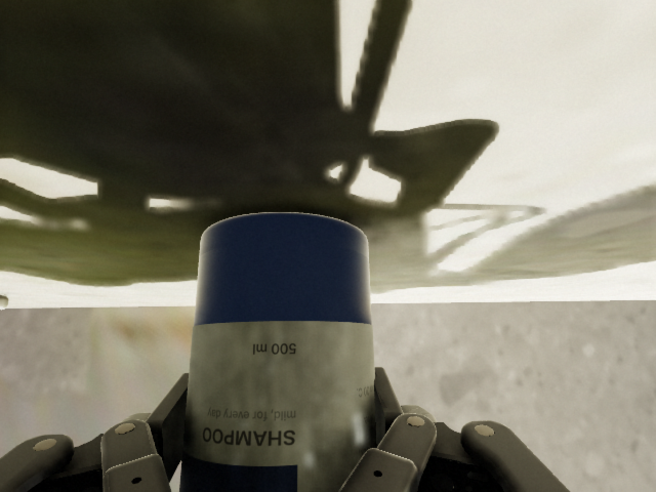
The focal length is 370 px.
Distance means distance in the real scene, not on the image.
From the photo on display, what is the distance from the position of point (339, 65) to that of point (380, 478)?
0.085 metres

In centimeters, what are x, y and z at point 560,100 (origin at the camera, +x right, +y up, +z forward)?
(4.7, 3.0, 7.6)

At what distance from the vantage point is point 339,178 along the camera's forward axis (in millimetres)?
109

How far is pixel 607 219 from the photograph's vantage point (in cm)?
14.8

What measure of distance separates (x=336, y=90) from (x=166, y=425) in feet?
0.365

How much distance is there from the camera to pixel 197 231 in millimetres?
154

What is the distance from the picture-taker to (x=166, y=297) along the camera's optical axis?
0.343 metres

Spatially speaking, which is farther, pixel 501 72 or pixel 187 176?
pixel 187 176

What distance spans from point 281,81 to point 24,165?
78 millimetres

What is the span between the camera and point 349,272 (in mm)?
134

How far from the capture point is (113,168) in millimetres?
101

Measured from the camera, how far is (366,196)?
12.1cm

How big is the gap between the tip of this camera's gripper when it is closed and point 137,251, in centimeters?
9.8

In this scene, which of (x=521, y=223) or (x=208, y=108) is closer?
(x=208, y=108)

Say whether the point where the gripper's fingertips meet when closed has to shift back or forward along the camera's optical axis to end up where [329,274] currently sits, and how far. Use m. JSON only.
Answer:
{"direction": "back", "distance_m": 0.033}

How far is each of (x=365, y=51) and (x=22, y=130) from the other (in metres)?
0.078

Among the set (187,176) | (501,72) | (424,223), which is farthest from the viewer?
(424,223)

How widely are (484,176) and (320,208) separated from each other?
5.4cm

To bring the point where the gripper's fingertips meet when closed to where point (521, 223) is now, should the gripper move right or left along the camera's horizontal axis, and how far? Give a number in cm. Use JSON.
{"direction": "right", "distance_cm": 9.7}

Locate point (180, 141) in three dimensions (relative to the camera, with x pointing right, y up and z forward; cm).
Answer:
(-3.5, 2.5, 8.8)

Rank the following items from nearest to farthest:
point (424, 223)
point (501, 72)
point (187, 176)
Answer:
point (501, 72), point (187, 176), point (424, 223)

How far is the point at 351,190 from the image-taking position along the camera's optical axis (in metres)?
0.117

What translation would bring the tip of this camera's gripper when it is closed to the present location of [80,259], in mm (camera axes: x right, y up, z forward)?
(-114, 53, 38)

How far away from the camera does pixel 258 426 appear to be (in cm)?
11.0

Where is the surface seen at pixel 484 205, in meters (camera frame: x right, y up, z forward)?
(0.055, 0.014, 0.131)

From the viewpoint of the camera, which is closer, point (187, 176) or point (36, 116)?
point (36, 116)

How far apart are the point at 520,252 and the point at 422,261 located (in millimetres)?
51
